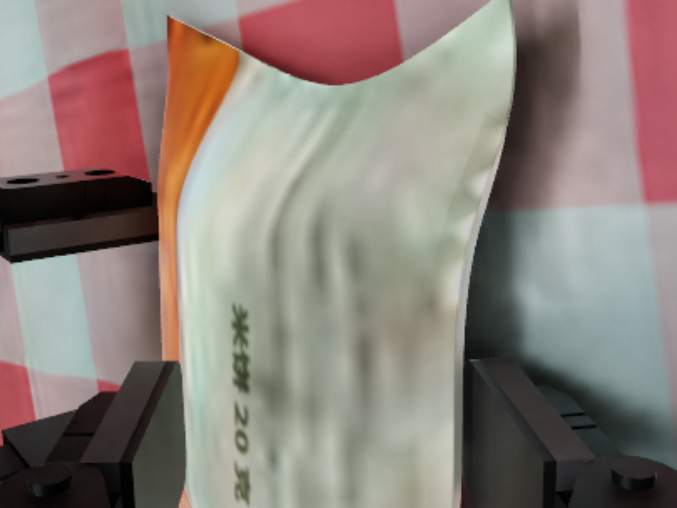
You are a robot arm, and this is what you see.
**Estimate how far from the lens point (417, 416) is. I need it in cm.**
14.7

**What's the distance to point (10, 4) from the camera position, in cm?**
24.9

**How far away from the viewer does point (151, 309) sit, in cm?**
22.8

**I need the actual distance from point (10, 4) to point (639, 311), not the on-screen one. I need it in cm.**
18.7

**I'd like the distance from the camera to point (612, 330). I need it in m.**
0.140

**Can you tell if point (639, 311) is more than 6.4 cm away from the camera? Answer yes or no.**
yes

